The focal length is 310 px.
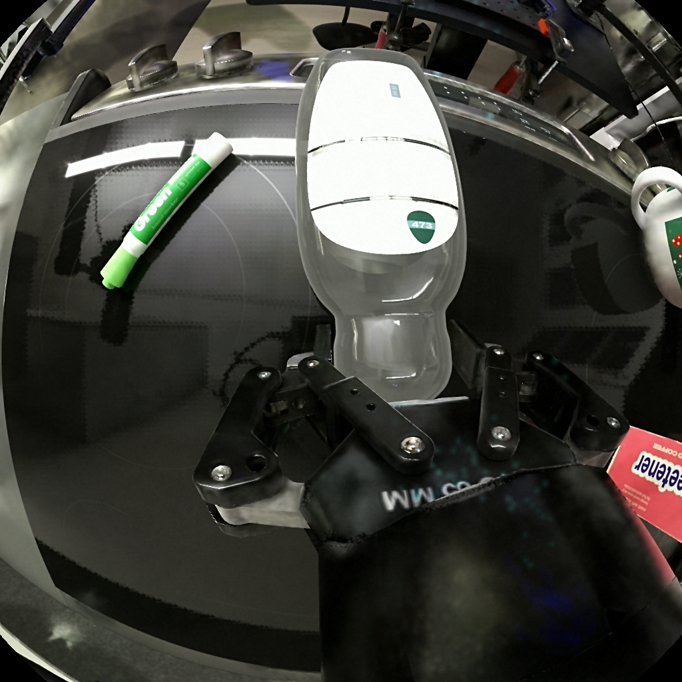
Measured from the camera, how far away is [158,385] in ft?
0.58

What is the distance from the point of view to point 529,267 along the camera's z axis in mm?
183

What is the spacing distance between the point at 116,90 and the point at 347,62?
0.26m

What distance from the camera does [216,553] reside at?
18.1cm

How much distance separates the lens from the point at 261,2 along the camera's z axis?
0.696ft

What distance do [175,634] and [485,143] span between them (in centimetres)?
52.7

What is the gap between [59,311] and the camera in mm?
170

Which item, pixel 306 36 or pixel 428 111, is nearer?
pixel 428 111

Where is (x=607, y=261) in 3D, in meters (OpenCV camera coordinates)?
(0.224, -0.067, 0.186)

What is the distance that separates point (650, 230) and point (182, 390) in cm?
39.2

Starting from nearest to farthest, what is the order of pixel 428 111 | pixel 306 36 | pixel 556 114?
pixel 428 111
pixel 556 114
pixel 306 36

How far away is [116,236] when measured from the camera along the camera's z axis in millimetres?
170

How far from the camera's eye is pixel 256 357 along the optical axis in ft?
0.58

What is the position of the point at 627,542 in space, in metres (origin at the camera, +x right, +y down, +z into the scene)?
(0.042, 0.029, 0.024)

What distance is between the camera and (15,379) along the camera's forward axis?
0.553ft

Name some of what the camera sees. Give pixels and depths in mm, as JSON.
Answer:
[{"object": "clear bottle", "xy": [397, 197], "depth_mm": 124}, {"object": "green marker", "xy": [184, 175], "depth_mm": 154}, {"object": "stove knob", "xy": [222, 52], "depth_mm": 161}]

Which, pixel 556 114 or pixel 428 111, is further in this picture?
pixel 556 114

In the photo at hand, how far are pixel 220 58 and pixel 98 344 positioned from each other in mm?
241
